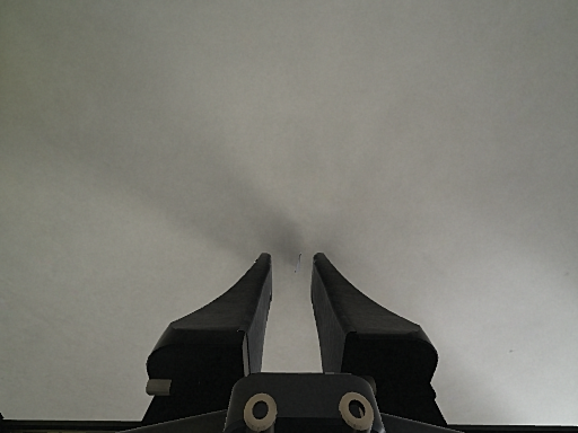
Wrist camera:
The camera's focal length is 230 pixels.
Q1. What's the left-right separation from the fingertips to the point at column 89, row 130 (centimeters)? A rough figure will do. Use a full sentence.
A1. Relative to the jaws, the side-to-side position of the point at column 89, row 130 is 10 centimeters to the left.

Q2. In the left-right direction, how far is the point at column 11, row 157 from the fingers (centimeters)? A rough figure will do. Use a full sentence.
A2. Centering the tool tip on the point at column 11, row 157 calls for a sideways translation of 14 centimeters to the left.

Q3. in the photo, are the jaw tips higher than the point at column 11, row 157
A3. No.

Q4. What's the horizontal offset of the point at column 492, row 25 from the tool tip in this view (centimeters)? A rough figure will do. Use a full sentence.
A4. The lateral offset of the point at column 492, row 25 from the gripper fingertips is 9 centimeters to the right.

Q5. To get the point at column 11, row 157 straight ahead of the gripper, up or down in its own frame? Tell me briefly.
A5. Shift up.

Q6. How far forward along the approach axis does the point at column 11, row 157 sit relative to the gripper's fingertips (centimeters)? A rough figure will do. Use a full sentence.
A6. Counting only the direction the gripper points, the point at column 11, row 157 is ahead of the jaw tips by 1 centimeter.

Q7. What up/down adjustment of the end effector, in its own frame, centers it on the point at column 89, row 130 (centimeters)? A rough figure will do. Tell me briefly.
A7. It's 7 centimeters up in the gripper's frame.

